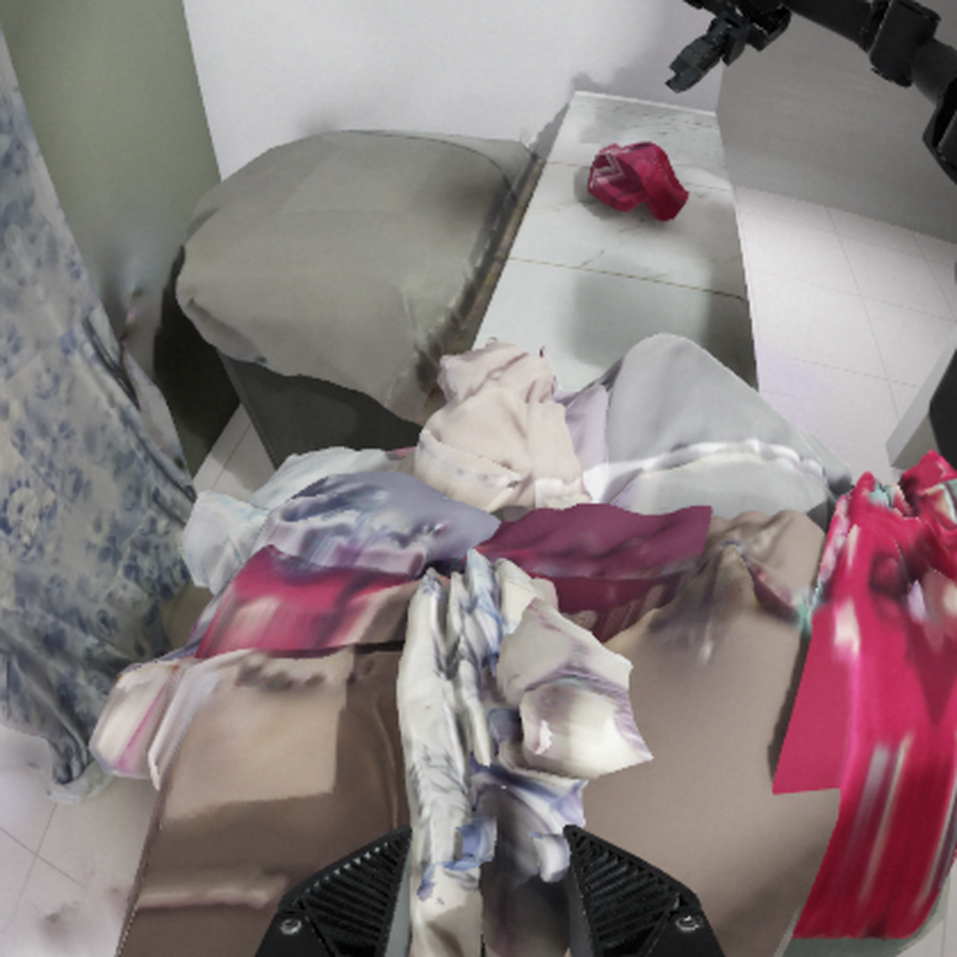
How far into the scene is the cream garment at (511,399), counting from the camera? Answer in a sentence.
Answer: The camera is separated from the cream garment at (511,399) by 12.6 inches.
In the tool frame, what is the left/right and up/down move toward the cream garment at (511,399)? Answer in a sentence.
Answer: To center the cream garment at (511,399) on the tool axis, the gripper moves 0.5 inches right and 5.8 inches up.
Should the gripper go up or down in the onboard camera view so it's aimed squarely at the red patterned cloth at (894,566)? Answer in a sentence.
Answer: To aim directly at the red patterned cloth at (894,566), the end effector must shift, in its own camera frame, up.
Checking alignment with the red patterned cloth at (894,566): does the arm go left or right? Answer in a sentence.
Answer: With the gripper as reference, the red patterned cloth at (894,566) sits to the right.
